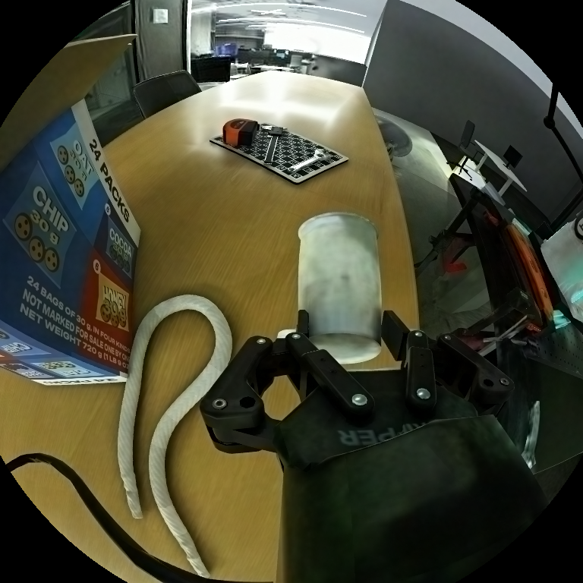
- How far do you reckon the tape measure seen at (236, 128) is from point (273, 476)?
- About 24.7 in.
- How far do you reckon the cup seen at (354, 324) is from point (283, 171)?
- About 15.0 in.
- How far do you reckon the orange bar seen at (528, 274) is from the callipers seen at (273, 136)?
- About 24.2 in.
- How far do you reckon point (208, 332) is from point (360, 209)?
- About 13.1 in.
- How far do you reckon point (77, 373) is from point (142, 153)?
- About 21.9 in.
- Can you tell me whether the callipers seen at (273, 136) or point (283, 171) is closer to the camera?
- Point (283, 171).
